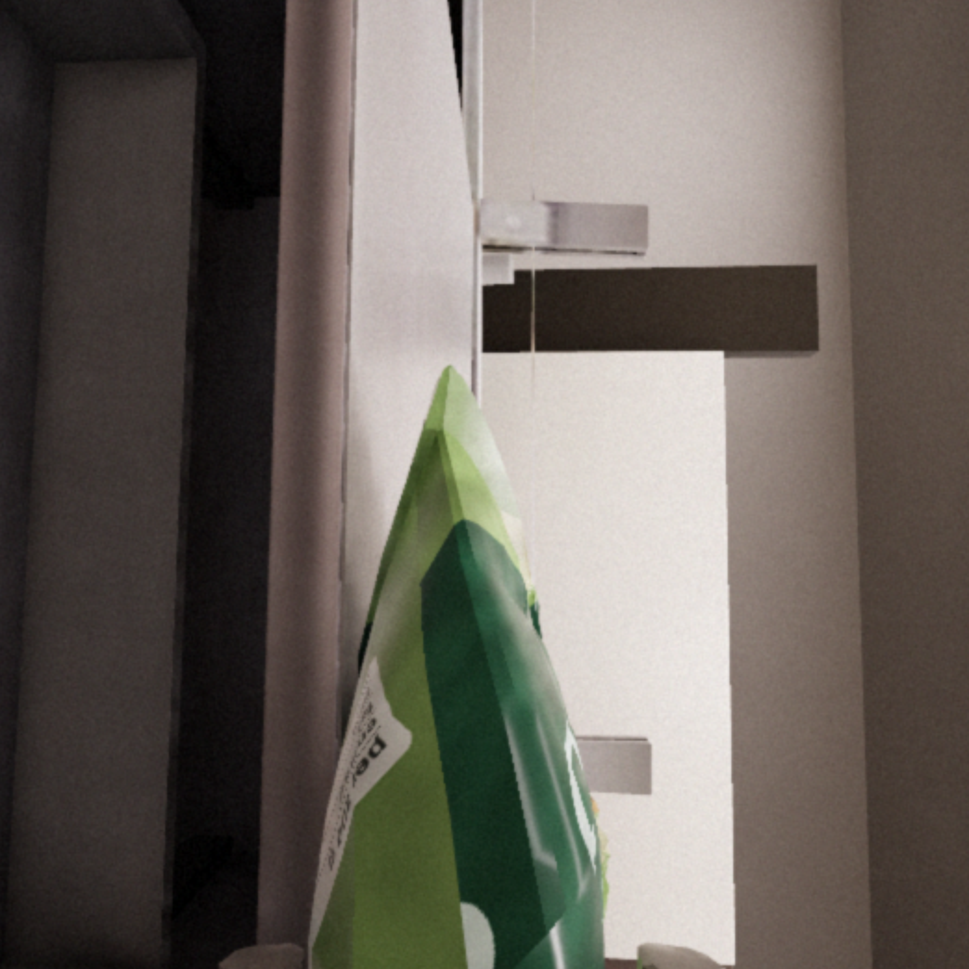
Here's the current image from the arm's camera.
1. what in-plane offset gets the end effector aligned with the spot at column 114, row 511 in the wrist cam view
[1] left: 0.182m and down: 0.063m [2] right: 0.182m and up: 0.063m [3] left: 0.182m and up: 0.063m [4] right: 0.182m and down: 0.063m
3
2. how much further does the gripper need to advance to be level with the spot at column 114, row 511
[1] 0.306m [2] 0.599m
1
